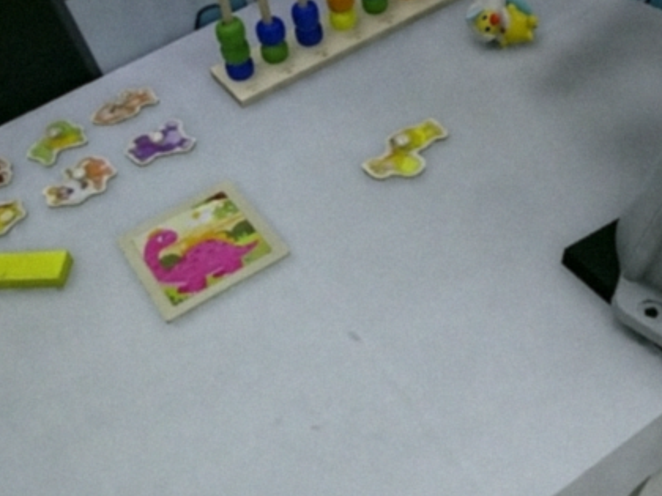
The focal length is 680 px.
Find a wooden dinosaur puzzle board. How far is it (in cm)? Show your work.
Position in the image: (141, 268)
Edge pixels: (141, 282), (260, 214)
Span in pixels = sqrt((260 - 141)^2 + (282 - 214)^2) = 137 px
Real span ≈ 11.1 cm
Distance = focal length * real span / span in pixels = 680 * 11.1 / 137 = 55.1 cm
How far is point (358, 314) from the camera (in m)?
0.49
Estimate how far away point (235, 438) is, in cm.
44.5
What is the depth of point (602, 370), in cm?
43.0
